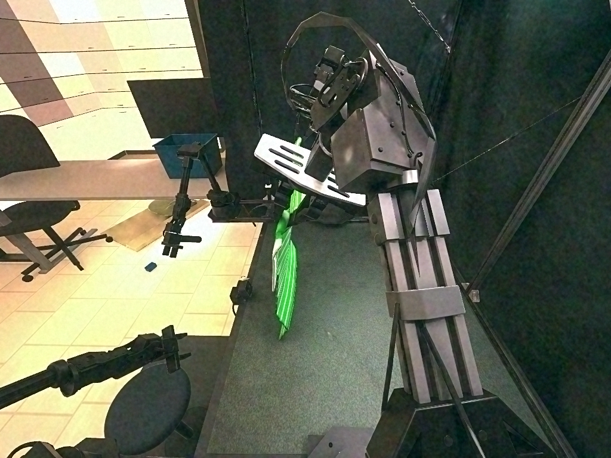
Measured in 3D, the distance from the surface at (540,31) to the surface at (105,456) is 131.3 centimeters.
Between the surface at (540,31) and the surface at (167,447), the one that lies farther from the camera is the surface at (167,447).
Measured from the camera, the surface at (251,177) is 125.0 centimeters away.
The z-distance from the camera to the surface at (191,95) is 160.1 centimeters.
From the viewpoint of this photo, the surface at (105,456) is 47.9 centimeters away.
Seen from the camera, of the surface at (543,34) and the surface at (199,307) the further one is the surface at (199,307).
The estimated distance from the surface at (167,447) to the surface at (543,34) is 192.0 centimeters.
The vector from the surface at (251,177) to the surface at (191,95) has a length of 87.5 centimeters.
